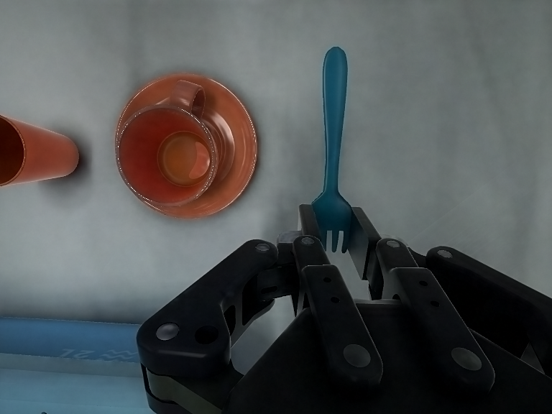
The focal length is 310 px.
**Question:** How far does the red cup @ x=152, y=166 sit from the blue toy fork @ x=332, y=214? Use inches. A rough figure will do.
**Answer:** My estimate is 5 inches.

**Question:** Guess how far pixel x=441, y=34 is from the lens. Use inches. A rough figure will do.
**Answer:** 8 inches.

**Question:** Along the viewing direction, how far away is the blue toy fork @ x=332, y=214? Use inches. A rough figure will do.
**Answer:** About 6 inches from the camera.

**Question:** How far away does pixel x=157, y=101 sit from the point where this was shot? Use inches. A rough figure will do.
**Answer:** Its depth is about 8 inches.

